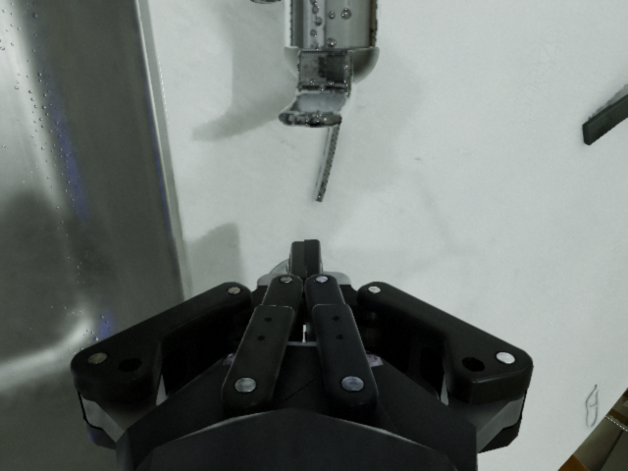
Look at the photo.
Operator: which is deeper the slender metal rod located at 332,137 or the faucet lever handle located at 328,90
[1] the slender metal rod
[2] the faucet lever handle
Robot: [1]
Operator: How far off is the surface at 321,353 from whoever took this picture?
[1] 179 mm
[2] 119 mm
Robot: [2]
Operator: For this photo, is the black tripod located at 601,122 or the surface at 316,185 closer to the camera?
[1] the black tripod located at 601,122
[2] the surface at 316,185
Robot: [2]
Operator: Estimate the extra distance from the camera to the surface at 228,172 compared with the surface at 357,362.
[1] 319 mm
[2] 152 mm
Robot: [2]
